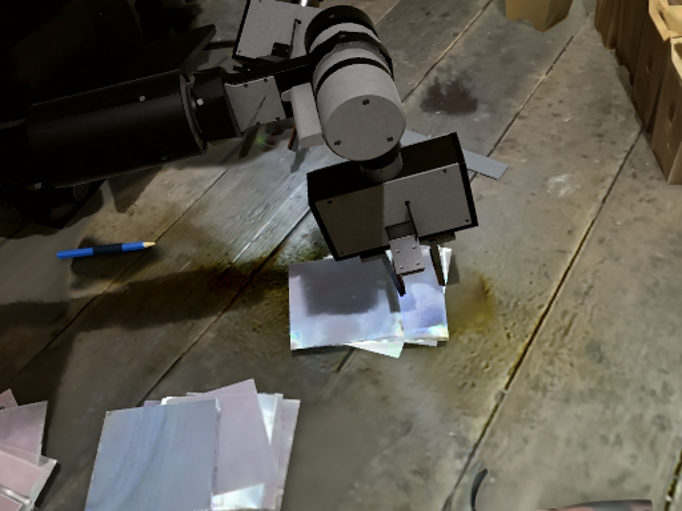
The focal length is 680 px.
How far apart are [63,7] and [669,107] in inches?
29.46

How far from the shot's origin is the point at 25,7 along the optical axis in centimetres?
80.9

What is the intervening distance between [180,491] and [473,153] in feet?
1.83

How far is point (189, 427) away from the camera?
65.8cm

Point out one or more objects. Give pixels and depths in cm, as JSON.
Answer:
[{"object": "long flat bar", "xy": [489, 168], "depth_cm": 88.6}]

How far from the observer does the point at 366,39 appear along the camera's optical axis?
0.47 metres

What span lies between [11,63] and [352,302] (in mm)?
497

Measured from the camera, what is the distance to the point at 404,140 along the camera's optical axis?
3.079 feet

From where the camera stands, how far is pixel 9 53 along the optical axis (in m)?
0.80

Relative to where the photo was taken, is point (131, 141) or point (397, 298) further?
point (397, 298)

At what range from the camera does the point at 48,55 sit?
0.84 meters

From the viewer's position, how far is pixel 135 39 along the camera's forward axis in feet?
2.99

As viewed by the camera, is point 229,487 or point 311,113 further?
point 229,487

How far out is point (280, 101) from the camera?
48.7 centimetres

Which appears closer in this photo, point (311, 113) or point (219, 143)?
point (311, 113)

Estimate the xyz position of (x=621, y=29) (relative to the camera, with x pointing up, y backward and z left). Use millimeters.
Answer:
(324, -980, -402)

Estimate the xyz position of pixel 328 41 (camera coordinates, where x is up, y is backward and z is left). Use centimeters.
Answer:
(14.7, -46.8, 0.9)

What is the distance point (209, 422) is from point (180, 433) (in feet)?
0.10
